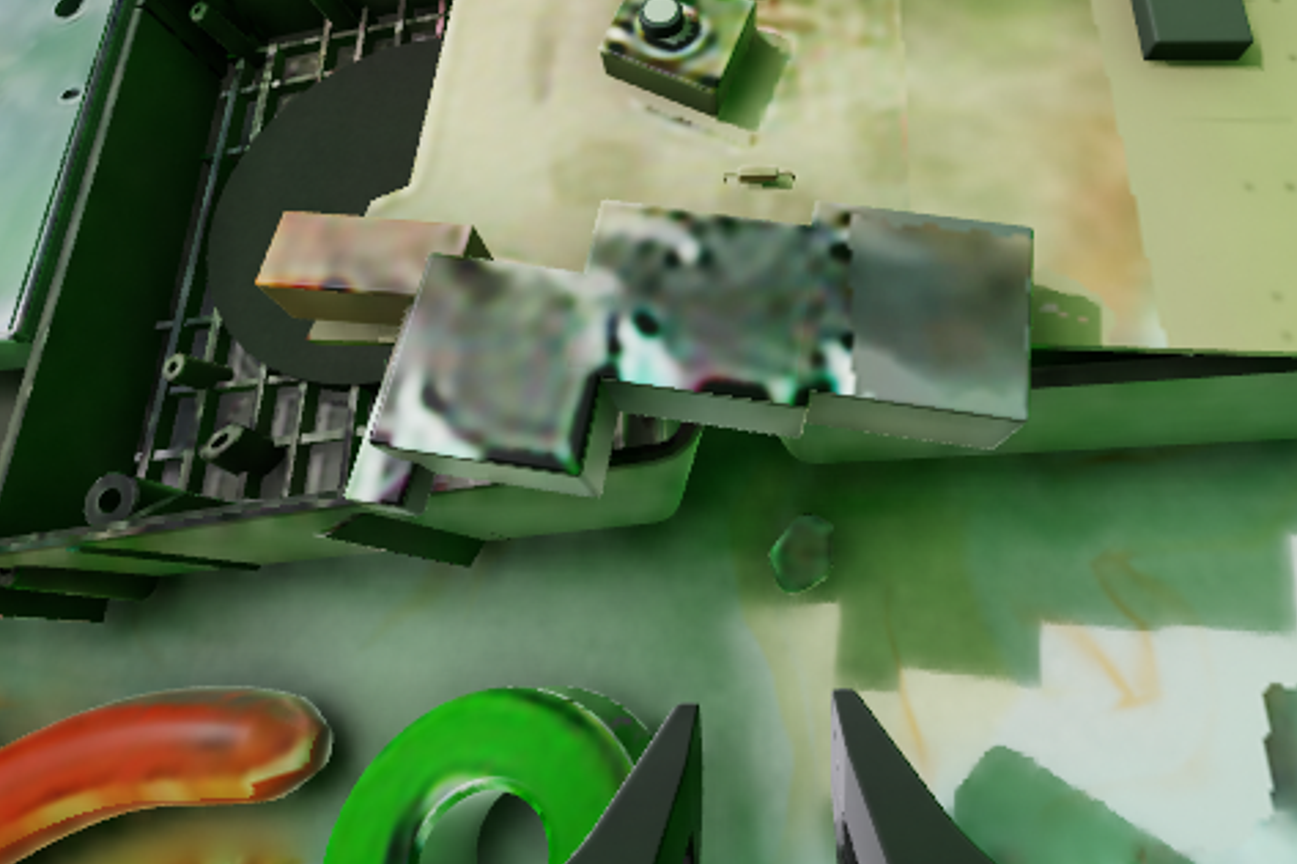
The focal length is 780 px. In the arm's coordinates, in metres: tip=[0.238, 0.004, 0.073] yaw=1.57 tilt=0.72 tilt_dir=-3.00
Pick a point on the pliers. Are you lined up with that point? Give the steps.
Pliers: pixel (75, 774)
Going straight down, the gripper lands at: (787, 722)
Offset right in the picture ≈ -0.119 m
Offset up in the picture ≈ -0.008 m
Picture right, in the arm's axes = (cos(yaw), sin(yaw)) = (cos(1.57), sin(1.57)) = (0.001, 1.000)
Picture up, in the arm's axes = (-sin(yaw), cos(yaw)) = (-1.000, 0.001)
Move = offset right · picture right + offset up · picture up = -0.119 · (0.001, 1.000) + (-0.008) · (-1.000, 0.001) = (0.008, -0.119) m
New position = tip + move = (0.238, 0.004) + (0.008, -0.119) = (0.246, -0.115) m
Length of the move = √(0.008² + (-0.119)²) = 0.119 m
Lined up (within 0.02 m)? 0.119 ≥ 0.02, so no
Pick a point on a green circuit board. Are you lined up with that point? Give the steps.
Green circuit board: pixel (656, 6)
Going straight down, the gripper lands at: (787, 722)
Offset right in the picture ≈ -0.007 m
Offset up in the picture ≈ 0.087 m
Picture right, in the arm's axes = (cos(yaw), sin(yaw)) = (cos(1.57), sin(1.57)) = (0.001, 1.000)
Picture up, in the arm's axes = (-sin(yaw), cos(yaw)) = (-1.000, 0.001)
Move = offset right · picture right + offset up · picture up = -0.007 · (0.001, 1.000) + 0.087 · (-1.000, 0.001) = (-0.087, -0.007) m
New position = tip + move = (0.238, 0.004) + (-0.087, -0.007) = (0.151, -0.003) m
Length of the move = √((-0.087)² + (-0.007)²) = 0.087 m
Lined up (within 0.02 m)? 0.087 ≥ 0.02, so no
